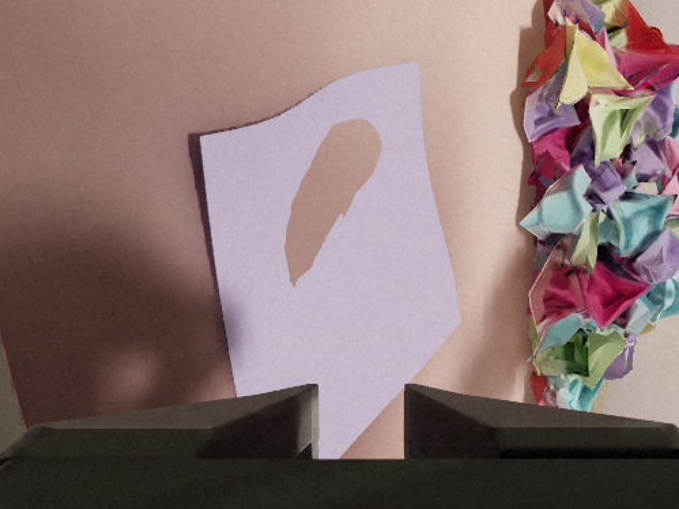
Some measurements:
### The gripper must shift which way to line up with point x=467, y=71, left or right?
right

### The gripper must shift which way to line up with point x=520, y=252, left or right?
right

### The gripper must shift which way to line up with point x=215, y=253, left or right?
left

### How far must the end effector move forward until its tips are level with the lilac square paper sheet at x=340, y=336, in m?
0.088

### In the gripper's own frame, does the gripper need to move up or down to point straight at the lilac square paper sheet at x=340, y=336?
down

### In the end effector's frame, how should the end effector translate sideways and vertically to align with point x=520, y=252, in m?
right: 0.112, then down: 0.027

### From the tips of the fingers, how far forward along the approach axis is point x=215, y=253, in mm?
35

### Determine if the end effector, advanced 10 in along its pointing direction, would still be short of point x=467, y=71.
no

